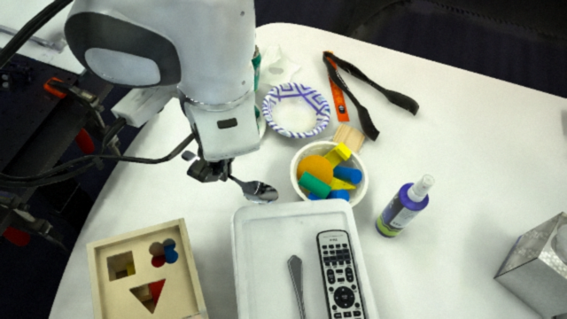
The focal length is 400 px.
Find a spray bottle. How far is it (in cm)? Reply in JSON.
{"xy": [412, 206], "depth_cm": 66.6}
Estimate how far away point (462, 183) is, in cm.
86.8
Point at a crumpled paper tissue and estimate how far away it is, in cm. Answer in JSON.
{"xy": [275, 58], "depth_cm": 93.6}
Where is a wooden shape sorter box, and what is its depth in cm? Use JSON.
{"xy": [100, 260], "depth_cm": 57.1}
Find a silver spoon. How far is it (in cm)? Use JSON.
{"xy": [256, 191], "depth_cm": 63.3}
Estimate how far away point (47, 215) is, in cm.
148.7
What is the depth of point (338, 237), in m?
0.61
